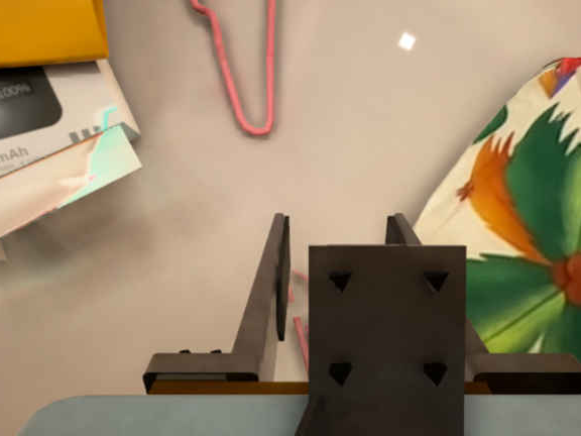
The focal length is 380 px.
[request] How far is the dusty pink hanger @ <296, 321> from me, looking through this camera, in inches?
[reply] Approx. 9.4 inches.
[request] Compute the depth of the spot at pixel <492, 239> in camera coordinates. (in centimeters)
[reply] Approx. 20.6 centimeters.
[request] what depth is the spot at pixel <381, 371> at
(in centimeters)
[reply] Approx. 6.5 centimeters.
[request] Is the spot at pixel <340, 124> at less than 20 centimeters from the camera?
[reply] Nope.
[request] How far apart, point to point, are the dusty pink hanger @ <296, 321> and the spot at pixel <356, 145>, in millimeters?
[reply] Approx. 122 millimeters.
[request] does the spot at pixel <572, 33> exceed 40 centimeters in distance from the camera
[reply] Nope.
